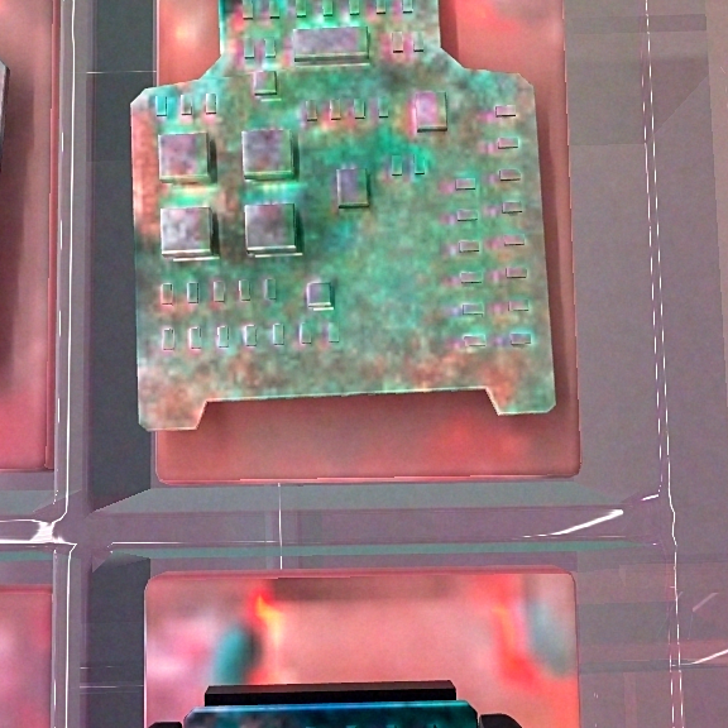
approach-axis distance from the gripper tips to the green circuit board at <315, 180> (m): 0.059
